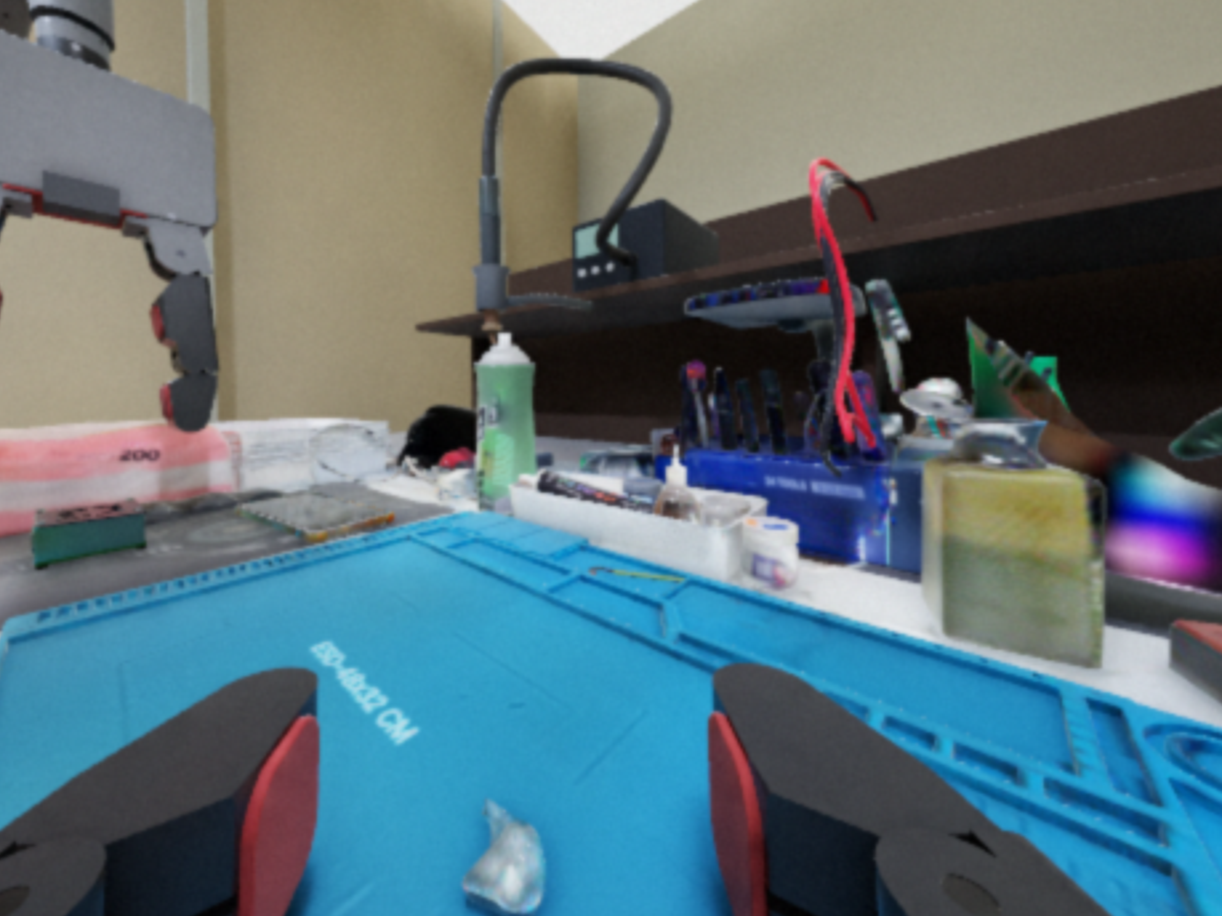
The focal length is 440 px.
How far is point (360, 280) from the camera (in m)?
1.647
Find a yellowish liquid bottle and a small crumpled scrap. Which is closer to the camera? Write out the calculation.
Yellowish liquid bottle: pixel (1026, 565), depth ~ 21.1 cm
Small crumpled scrap: pixel (499, 885), depth ~ 10.8 cm
Depths: 10.8 < 21.1
Closer: small crumpled scrap
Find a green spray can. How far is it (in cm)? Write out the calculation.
Pixel: (512, 456)
Endpoints: (476, 425), (532, 424)
Size in the image = sqrt((532 - 476)**2 + (425 - 424)**2) = 56 px
Physical size ~ 5.9 cm
Distance from the camera = focal length * physical size / size in the image = 440 * 5.9 / 56 = 46.4 cm
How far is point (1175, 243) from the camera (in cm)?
49.9
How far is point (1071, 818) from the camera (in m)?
0.126
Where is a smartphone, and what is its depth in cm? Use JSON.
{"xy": [326, 515], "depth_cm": 42.6}
